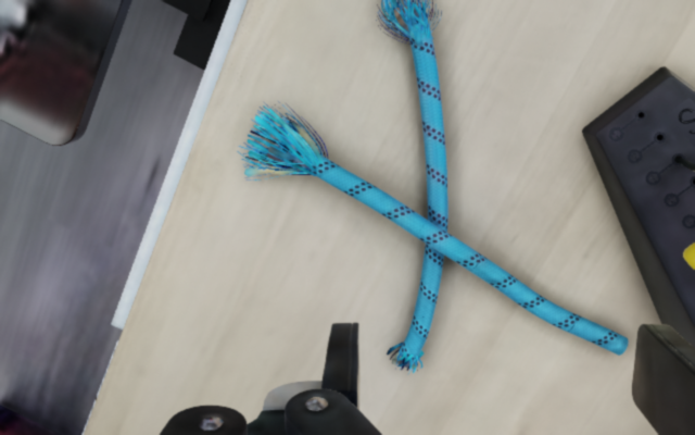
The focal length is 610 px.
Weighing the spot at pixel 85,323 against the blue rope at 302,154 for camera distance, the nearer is the blue rope at 302,154.
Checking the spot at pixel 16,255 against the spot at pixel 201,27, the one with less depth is the spot at pixel 201,27.
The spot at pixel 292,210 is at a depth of 401 mm.
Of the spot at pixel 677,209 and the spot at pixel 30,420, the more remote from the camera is the spot at pixel 30,420.
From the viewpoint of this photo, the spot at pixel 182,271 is 421 mm away.
